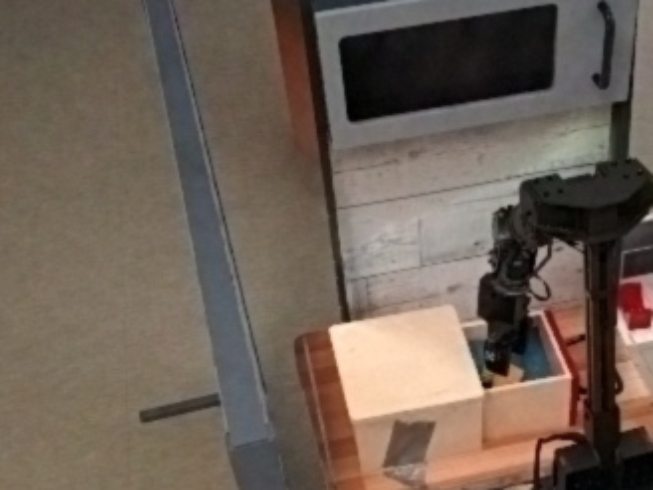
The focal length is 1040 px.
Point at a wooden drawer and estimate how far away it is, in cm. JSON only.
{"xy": [550, 395], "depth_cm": 119.6}
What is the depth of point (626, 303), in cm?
136.9
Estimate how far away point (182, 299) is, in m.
2.23
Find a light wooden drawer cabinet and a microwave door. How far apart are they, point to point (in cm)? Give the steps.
Light wooden drawer cabinet: pixel (403, 357), depth ~ 119.8 cm
Microwave door: pixel (508, 70), depth ~ 105.9 cm
Difference across the image ~ 30.9 cm
Depth difference = 119.8 - 105.9 = 13.9 cm
Total distance = sqrt(difference across the image**2 + depth difference**2) = sqrt(30.9**2 + 13.9**2) = 33.9 cm
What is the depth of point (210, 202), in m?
1.10
